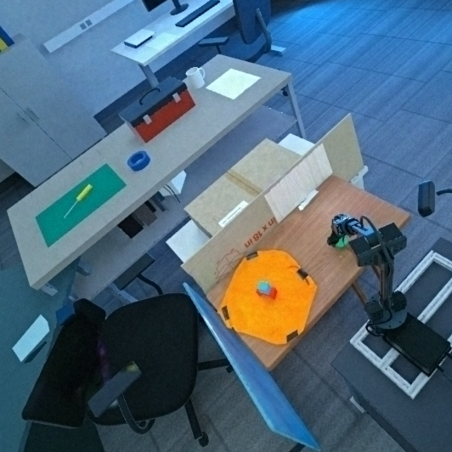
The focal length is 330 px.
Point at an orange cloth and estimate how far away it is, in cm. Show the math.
Position in the image: (264, 268)
Endpoints: (255, 336), (284, 251)
Span in the image = √((284 − 255)² + (336 − 251)²) = 90 px
Physical span ≈ 29.3 cm
Depth = focal length × physical span / span in the image = 330 × 29.3 / 90 = 107.4 cm
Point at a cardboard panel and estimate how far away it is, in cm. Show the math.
Position in the image: (338, 153)
Endpoints: (197, 283), (357, 140)
Span in the image = √((357 − 197)² + (283 − 140)²) = 215 px
Physical span ≈ 82.2 cm
Depth = focal length × physical span / span in the image = 330 × 82.2 / 215 = 126.2 cm
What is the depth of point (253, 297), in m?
1.081
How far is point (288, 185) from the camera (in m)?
1.191
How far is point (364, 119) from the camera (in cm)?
247.8
